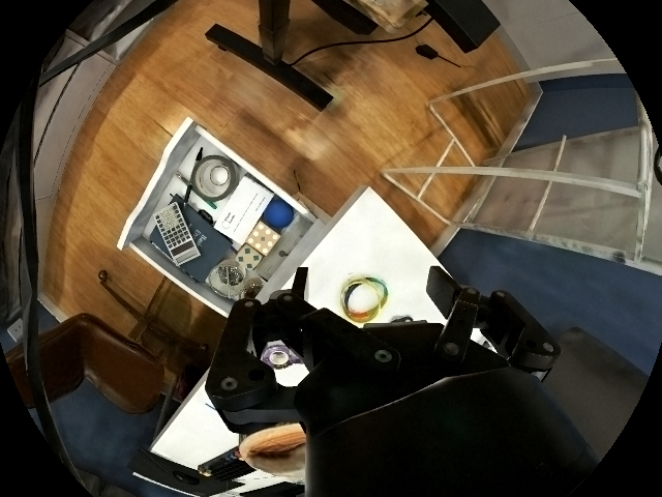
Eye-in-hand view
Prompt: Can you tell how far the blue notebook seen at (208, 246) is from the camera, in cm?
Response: That's 49.0 cm.

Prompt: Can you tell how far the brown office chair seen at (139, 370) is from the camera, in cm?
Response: That's 59.8 cm.

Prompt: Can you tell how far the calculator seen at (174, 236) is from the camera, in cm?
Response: That's 45.2 cm.

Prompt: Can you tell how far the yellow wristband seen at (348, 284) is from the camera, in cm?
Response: That's 32.6 cm.

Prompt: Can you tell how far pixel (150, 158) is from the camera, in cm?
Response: That's 80.1 cm.

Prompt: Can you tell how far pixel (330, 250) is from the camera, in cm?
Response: That's 31.6 cm.

